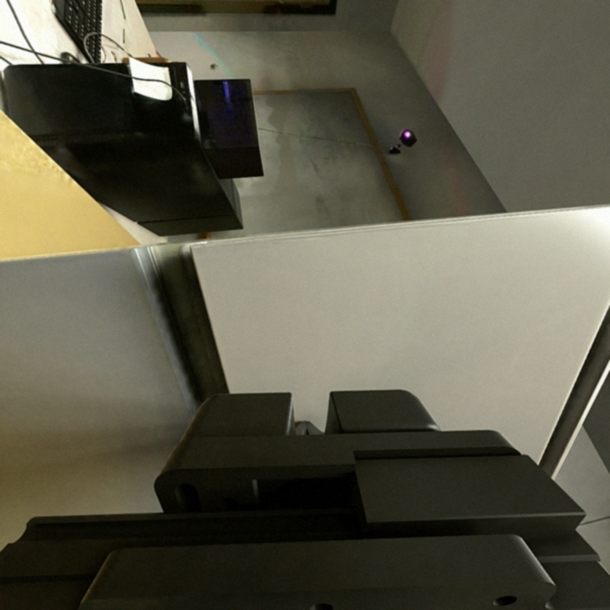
dist the black box at <233, 149> to point <50, 457>?
Answer: 65.6 centimeters.
dist point <503, 345> to point <23, 100>?
Answer: 95.5 centimeters.
dist point <529, 258> to point <9, 395>?
Answer: 33.1 centimeters.
